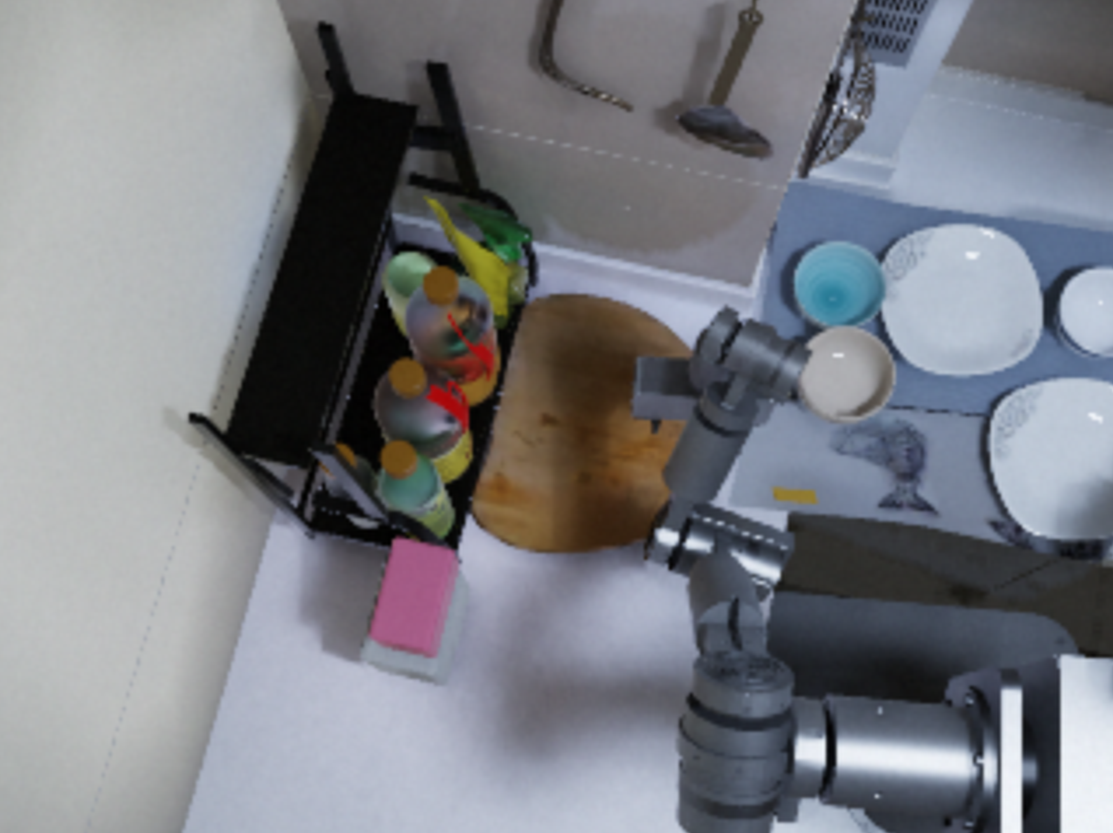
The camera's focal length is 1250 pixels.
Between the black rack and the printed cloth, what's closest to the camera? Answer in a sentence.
Between the black rack and the printed cloth, the lens is nearest to the black rack.

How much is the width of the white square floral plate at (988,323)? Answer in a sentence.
The white square floral plate at (988,323) has a width of 0.20 meters.

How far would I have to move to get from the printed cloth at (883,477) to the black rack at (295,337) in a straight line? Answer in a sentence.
The estimated distance from the black rack at (295,337) to the printed cloth at (883,477) is 0.80 meters.

